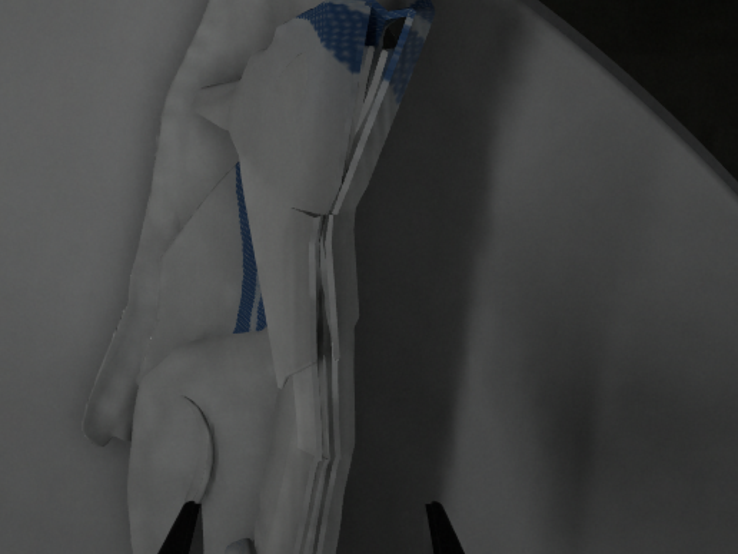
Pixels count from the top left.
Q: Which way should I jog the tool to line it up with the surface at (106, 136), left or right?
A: left
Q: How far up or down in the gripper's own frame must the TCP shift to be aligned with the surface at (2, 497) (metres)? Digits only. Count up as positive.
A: -0.109
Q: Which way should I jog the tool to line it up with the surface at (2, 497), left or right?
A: left
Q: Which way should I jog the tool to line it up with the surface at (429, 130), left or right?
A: right
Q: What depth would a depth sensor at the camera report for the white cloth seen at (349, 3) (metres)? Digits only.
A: 0.157
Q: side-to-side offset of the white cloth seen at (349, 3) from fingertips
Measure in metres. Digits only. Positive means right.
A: 0.007
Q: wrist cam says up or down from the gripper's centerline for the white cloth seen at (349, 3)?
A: up
